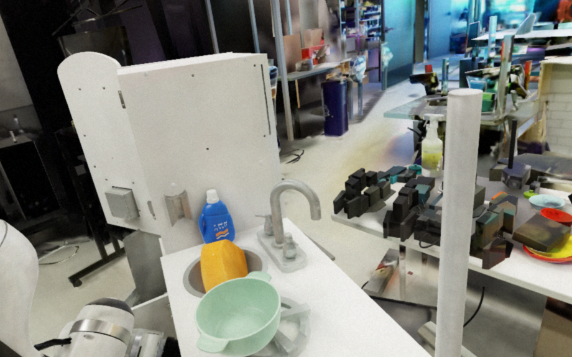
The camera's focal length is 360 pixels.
- Report the point-to-point distance between the tap knob at pixel (288, 249) and the light green bowl at pixel (226, 325). Give it in cm. A rough figure will do.
- Around 19 cm
- Distance of the spray bottle at pixel (429, 154) from camera < 70 cm?
- No
- Which is nearer to the camera, would you say: the light green bowl at pixel (226, 325) or the blue detergent bottle at pixel (220, 217)?
- The light green bowl
- How do the spot at (22, 287) and the tap spout at pixel (309, 192) compare, which is closer to the camera?
- The spot at (22, 287)
